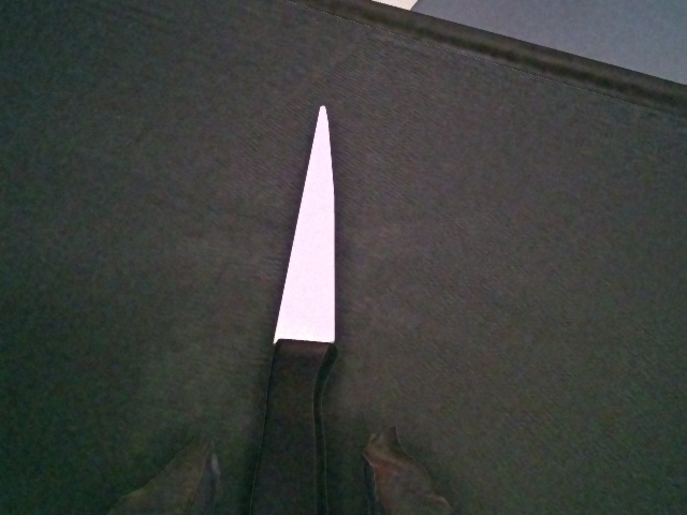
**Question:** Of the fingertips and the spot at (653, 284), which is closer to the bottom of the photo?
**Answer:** the fingertips

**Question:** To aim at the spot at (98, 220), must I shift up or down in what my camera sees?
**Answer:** up

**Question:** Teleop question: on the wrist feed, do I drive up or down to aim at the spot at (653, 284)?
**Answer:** up

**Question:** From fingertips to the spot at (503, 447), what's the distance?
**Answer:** approximately 5.1 cm

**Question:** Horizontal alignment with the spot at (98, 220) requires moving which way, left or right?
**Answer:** left

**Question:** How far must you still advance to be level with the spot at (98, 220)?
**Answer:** approximately 6.5 cm

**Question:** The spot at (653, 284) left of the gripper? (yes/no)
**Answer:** no

